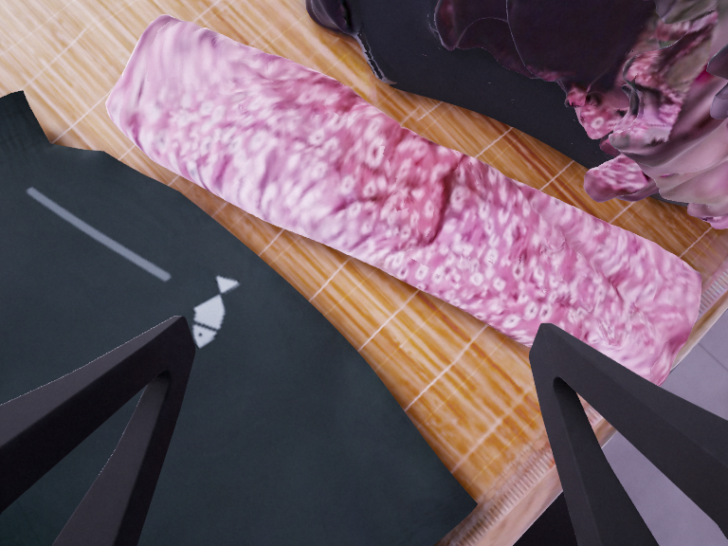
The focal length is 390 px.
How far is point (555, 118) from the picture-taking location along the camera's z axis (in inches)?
12.62

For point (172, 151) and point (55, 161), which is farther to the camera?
point (55, 161)

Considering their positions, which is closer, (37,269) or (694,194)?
(694,194)

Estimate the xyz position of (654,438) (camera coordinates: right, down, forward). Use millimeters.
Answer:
(51, 29, 68)

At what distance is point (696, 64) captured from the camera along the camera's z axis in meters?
0.181

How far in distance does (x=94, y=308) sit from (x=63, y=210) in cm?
8.9

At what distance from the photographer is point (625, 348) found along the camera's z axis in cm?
29.5

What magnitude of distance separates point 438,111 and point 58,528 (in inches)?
18.45

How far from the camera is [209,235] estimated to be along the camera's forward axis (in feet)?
1.062

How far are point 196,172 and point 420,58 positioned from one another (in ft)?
0.668

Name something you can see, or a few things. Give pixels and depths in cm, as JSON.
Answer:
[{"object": "pink patterned garment", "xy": [452, 211], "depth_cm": 30.8}]

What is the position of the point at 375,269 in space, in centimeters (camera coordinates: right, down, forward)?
(1.0, -0.3, 33.7)

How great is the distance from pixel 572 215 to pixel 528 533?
57.6 centimetres

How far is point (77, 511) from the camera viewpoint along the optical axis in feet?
0.279

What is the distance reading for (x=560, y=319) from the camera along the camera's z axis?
0.298 metres

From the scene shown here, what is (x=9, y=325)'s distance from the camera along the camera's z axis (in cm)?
32.0

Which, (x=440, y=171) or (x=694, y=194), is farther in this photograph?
(x=440, y=171)

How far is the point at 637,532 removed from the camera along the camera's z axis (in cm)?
8.4
